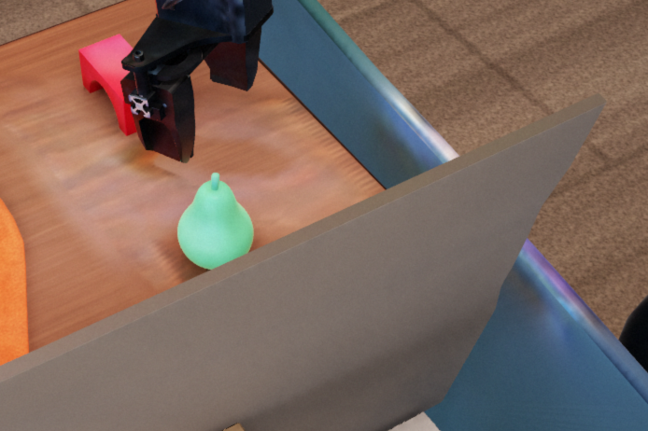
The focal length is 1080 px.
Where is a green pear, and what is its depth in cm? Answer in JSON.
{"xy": [209, 245], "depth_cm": 57.3}
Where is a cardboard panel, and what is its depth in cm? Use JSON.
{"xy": [212, 360], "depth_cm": 43.2}
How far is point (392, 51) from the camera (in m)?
1.802
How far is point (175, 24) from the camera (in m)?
0.482
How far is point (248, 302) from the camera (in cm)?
40.6
